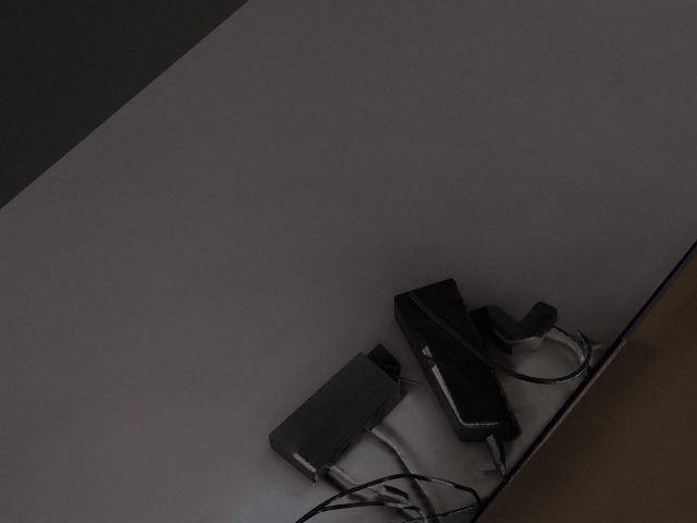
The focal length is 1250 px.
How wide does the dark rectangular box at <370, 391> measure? 7 cm
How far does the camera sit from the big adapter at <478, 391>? 139 cm
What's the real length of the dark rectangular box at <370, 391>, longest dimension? 15 cm
